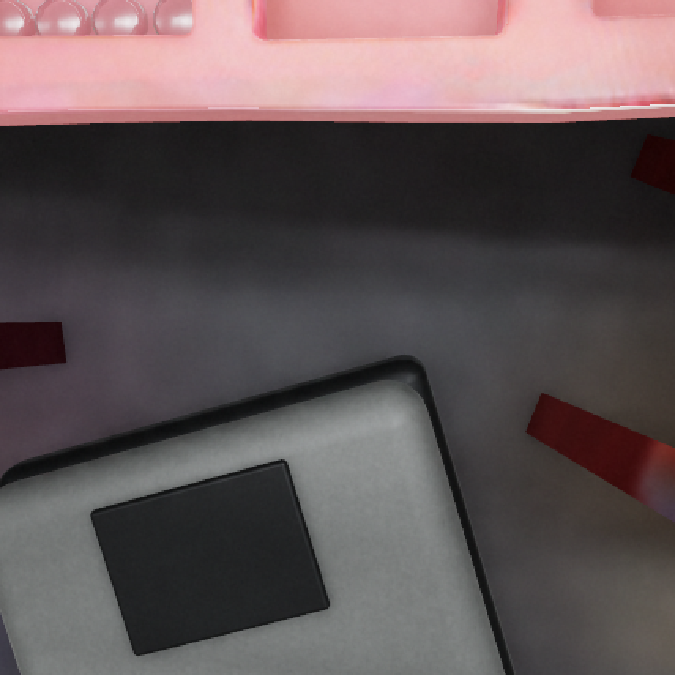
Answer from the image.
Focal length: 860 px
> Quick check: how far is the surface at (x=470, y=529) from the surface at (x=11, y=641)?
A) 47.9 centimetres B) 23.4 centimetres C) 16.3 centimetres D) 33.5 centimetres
A
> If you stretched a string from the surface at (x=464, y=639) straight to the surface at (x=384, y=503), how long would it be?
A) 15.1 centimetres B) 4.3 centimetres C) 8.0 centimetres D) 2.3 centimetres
A
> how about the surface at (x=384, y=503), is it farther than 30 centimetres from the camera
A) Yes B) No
A
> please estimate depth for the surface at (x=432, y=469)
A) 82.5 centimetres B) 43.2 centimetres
A
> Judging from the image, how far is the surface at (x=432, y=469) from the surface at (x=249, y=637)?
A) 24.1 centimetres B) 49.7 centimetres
A
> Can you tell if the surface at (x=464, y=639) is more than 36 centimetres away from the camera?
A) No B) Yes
B
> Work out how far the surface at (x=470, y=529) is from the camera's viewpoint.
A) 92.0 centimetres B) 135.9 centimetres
A
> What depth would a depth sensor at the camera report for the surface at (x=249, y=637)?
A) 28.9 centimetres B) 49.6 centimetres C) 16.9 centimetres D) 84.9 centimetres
D
